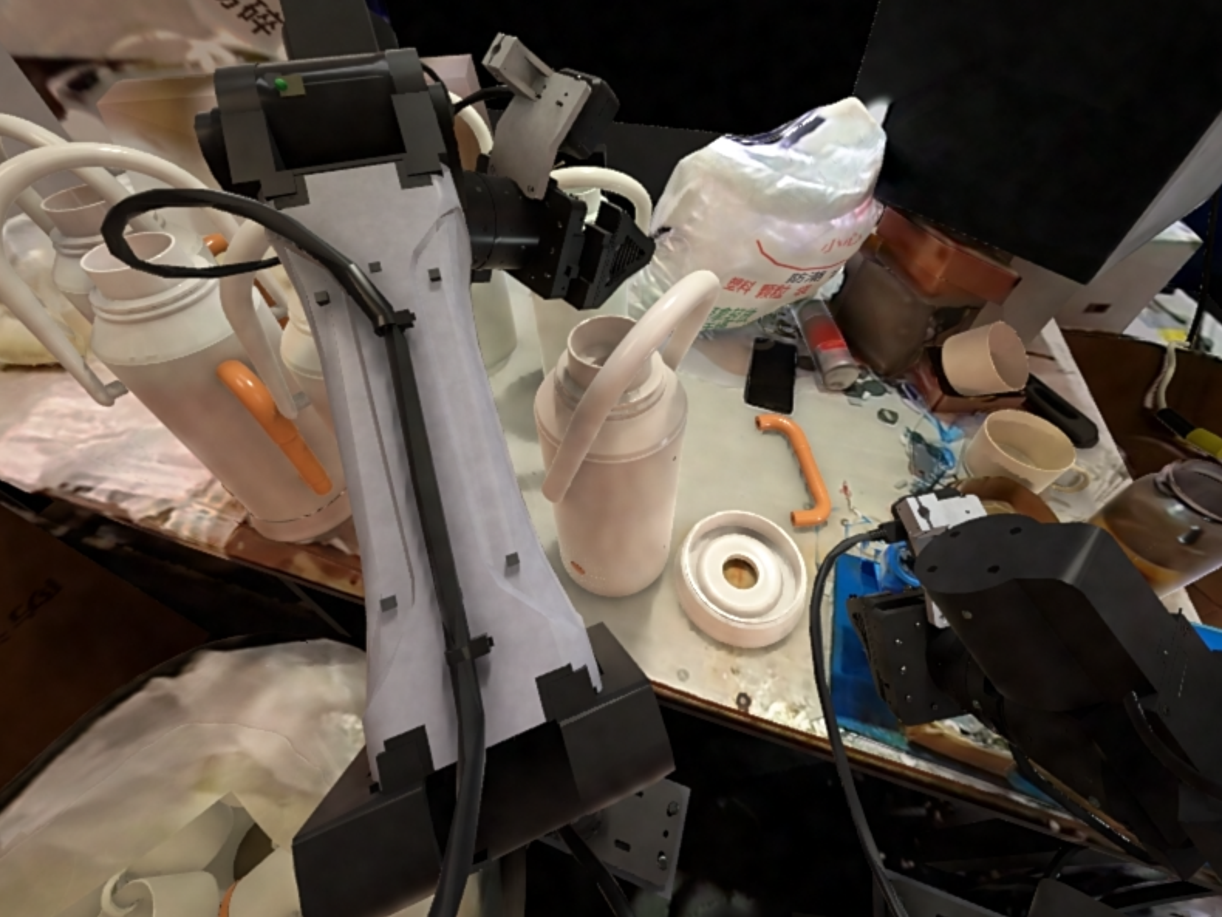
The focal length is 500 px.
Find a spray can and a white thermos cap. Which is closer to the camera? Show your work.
Spray can: pixel (822, 345), depth ≈ 87.9 cm
White thermos cap: pixel (746, 616), depth ≈ 58.9 cm
Depths: 58.9 < 87.9
Answer: white thermos cap
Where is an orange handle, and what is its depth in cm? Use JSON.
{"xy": [819, 495], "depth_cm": 70.0}
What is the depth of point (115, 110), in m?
1.15
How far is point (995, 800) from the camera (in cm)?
49.1
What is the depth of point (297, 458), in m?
0.54
